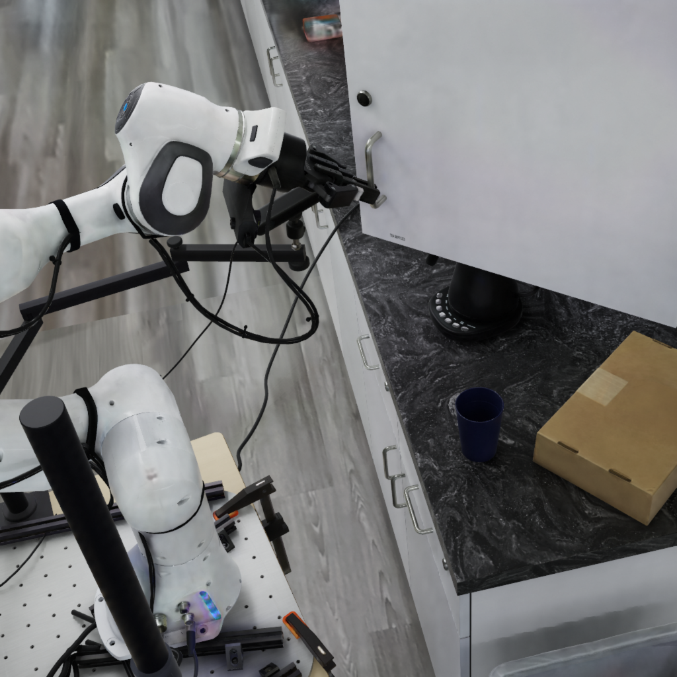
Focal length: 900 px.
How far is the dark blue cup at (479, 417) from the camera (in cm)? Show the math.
Actual size ≈ 13.3 cm
Edge pixels: (479, 387), (479, 462)
Size in the image = 462 - 387 = 75 px
Depth = focal length × actual size / size in the image = 900 × 13.3 / 75 = 159.6 cm
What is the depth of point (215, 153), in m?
1.100
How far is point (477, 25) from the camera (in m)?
1.027
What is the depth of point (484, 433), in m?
1.520
